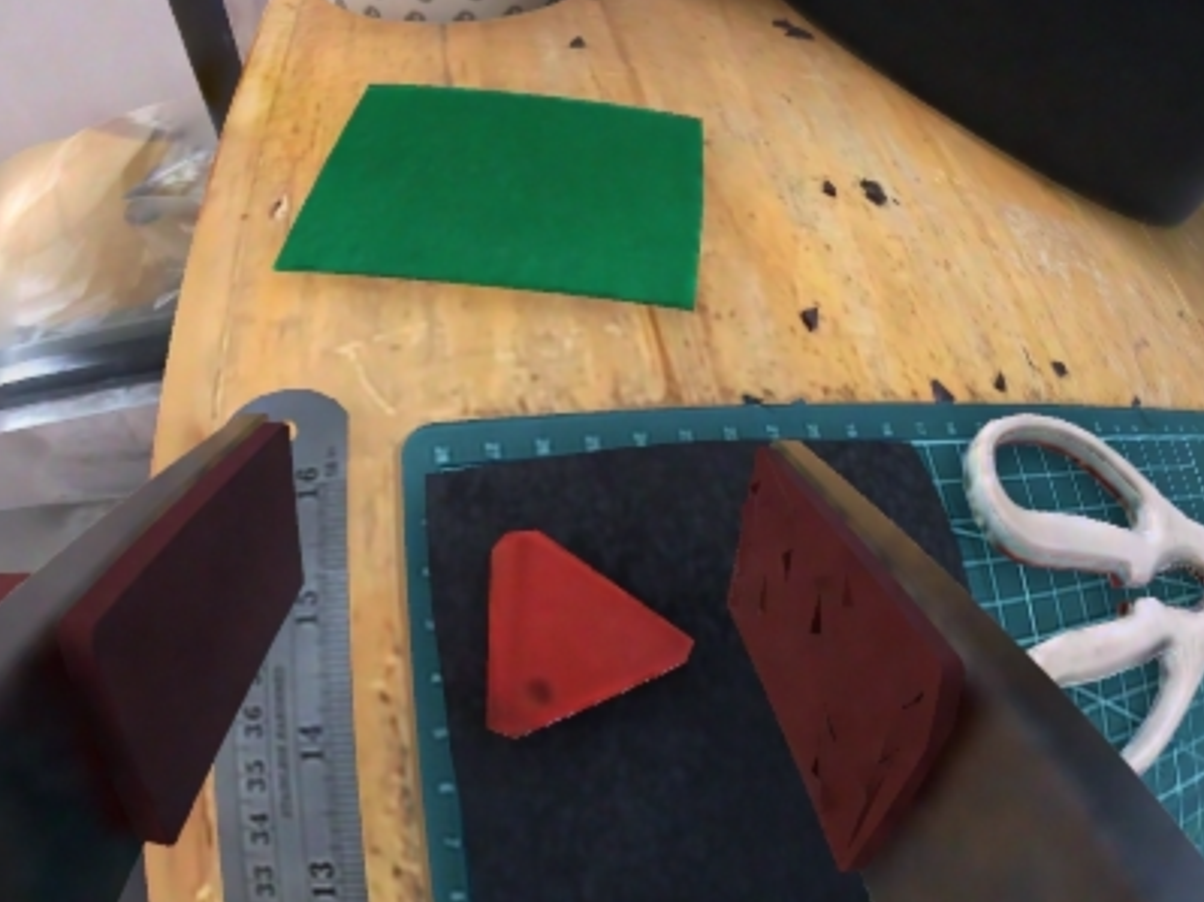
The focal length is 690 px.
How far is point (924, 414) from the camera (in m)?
0.148
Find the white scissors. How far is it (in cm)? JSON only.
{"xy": [1124, 553], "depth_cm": 12.8}
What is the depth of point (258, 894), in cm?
10.9
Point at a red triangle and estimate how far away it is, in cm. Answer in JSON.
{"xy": [565, 665], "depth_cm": 11.5}
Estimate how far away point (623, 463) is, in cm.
13.4
